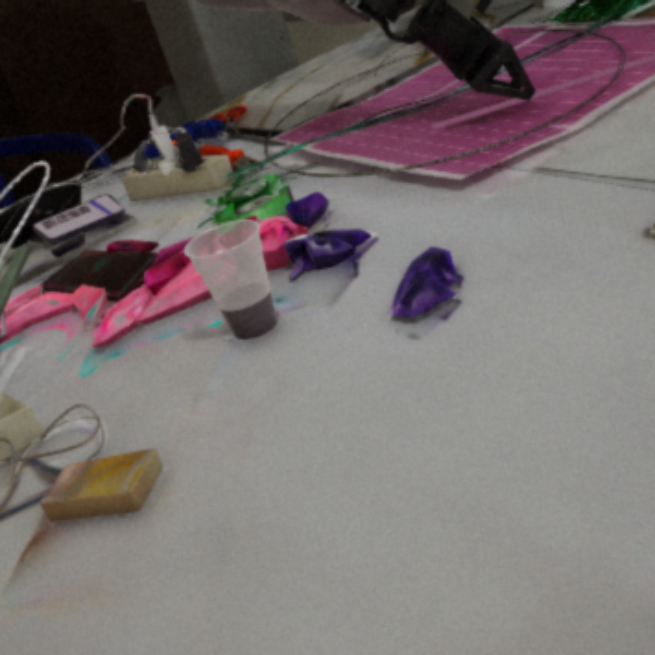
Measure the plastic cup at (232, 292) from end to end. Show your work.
Physical size ≈ 11.1 cm
Endpoints: (219, 225), (242, 339)
Size in the image = √((242 − 219)² + (339 − 225)²) = 116 px
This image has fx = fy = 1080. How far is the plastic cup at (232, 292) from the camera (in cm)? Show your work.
Distance from the camera = focal length × physical size / size in the image = 1080 × 11.1 / 116 = 103.3 cm
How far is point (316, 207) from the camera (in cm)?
123.0
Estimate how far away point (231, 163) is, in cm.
147.8
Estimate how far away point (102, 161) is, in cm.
237.3
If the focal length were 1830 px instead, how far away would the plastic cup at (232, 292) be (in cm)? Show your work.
Distance from the camera = focal length × physical size / size in the image = 1830 × 11.1 / 116 = 175.1 cm
